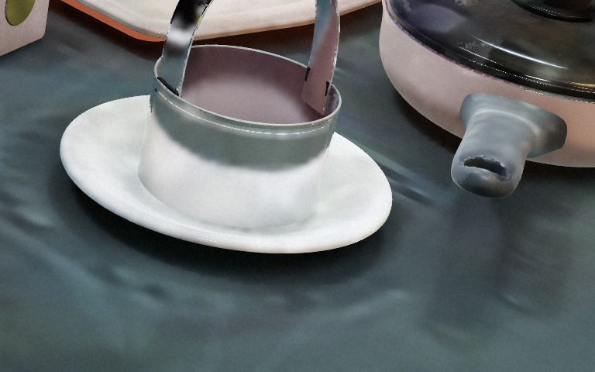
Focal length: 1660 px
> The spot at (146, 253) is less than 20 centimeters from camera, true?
no
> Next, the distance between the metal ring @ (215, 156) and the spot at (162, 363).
approximately 7.5 centimeters
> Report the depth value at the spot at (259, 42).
approximately 61.7 centimeters
